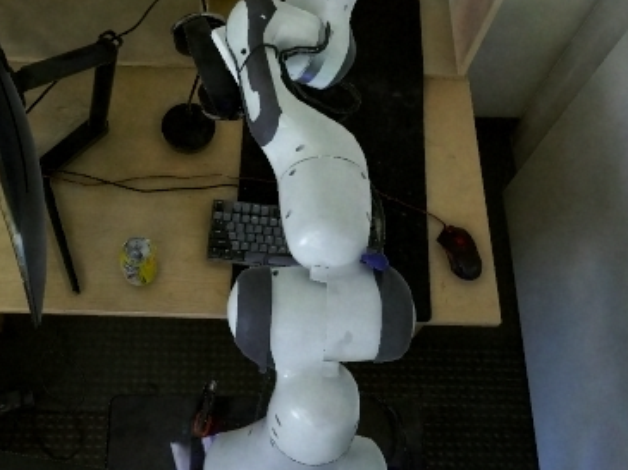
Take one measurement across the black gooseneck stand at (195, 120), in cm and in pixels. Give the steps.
Physical span ≈ 11.2 cm
Opposite edges: (176, 105), (214, 135)
Apparent span = √((214 - 176)² + (135 - 105)²) = 48 px
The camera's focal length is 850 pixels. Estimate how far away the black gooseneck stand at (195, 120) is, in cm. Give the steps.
Depth = focal length · physical span / apparent span = 850 · 11.2 / 48 = 198.3 cm
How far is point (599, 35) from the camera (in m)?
2.15
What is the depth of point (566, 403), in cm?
212.3
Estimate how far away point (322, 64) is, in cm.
117.2
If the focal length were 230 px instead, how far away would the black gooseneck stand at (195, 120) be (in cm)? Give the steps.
Depth = focal length · physical span / apparent span = 230 · 11.2 / 48 = 53.7 cm
